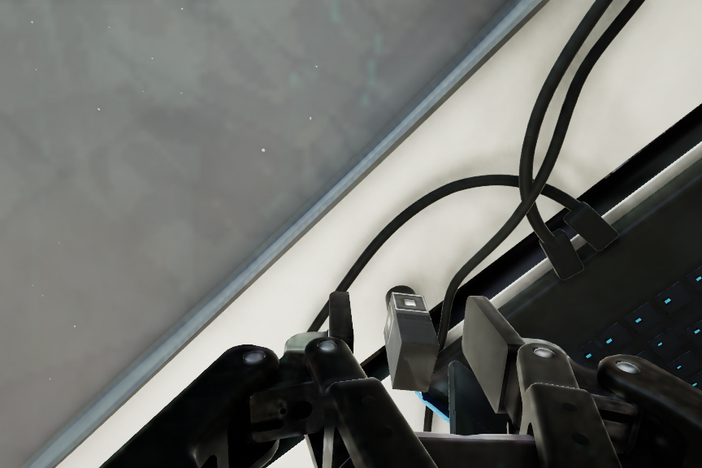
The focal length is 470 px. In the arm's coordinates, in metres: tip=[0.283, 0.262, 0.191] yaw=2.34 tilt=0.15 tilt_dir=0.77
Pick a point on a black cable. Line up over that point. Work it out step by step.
Black cable: pixel (570, 102)
Where the gripper would land: (377, 196)
Gap right in the image ≈ 0.085 m
Gap up in the image ≈ 0.061 m
Image right, in the arm's axes = (cos(yaw), sin(yaw)) = (cos(2.34), sin(2.34)) = (-0.696, 0.718)
Image up, in the arm's axes = (-sin(yaw), cos(yaw)) = (-0.718, -0.696)
Move = gap right × image right + gap up × image up = 0.085 × (-0.696, 0.718) + 0.061 × (-0.718, -0.696) = (-0.103, 0.019) m
New position = tip + move = (0.283, 0.262) + (-0.103, 0.019) = (0.180, 0.281) m
Distance to move = √((-0.103)² + 0.019²) = 0.105 m
Already lined up (within 0.02 m)? 0.105 ≥ 0.02, so no
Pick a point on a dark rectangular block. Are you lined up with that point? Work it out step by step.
Dark rectangular block: pixel (413, 366)
Where the gripper would land: (377, 196)
Gap right in the image ≈ 0.019 m
Gap up in the image ≈ -0.071 m
Image right, in the arm's axes = (cos(yaw), sin(yaw)) = (cos(2.34), sin(2.34)) = (-0.696, 0.718)
Image up, in the arm's axes = (-sin(yaw), cos(yaw)) = (-0.718, -0.696)
Move = gap right × image right + gap up × image up = 0.019 × (-0.696, 0.718) + (-0.071) × (-0.718, -0.696) = (0.038, 0.063) m
New position = tip + move = (0.283, 0.262) + (0.038, 0.063) = (0.321, 0.325) m
Distance to move = √(0.038² + 0.063²) = 0.074 m
Lined up (within 0.02 m)? 0.074 ≥ 0.02, so no
